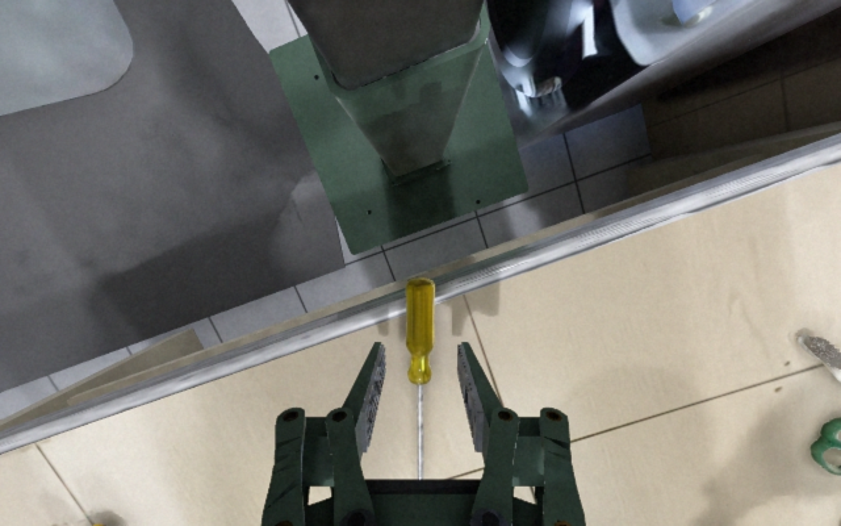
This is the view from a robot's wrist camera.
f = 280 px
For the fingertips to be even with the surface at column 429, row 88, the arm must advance 5 inches.
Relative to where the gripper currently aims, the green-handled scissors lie 14 inches right and 3 inches down.
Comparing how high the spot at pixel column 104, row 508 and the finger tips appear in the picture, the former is lower.
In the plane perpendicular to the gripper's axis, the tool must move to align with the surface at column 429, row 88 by 0 inches right and 9 inches up.
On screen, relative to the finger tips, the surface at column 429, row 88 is higher.
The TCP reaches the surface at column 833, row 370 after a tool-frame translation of 13 inches right, 1 inch down and 1 inch forward.
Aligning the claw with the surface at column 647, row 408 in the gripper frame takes 8 inches right and 3 inches down.
